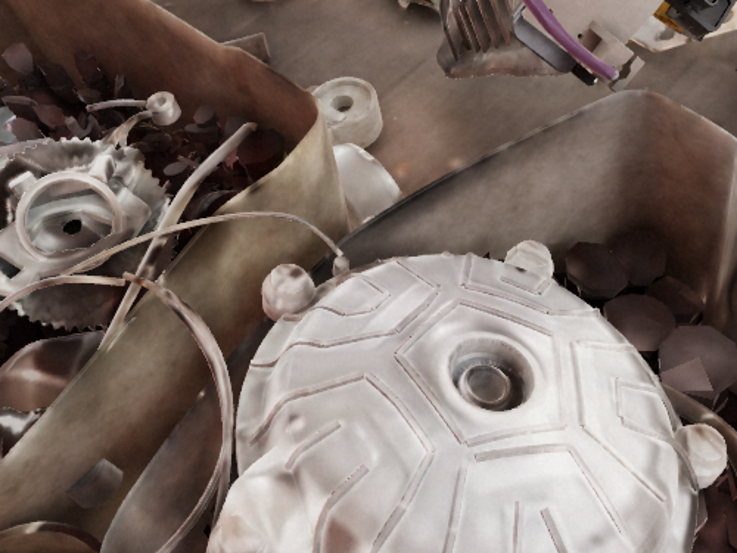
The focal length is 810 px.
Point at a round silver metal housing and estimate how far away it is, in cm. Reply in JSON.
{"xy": [500, 388], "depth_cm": 30.7}
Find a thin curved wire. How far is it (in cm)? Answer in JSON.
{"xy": [192, 314], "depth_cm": 32.6}
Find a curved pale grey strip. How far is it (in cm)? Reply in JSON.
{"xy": [187, 190], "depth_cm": 37.6}
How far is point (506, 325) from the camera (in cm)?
31.5
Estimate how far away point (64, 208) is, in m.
0.400
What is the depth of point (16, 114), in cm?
47.9
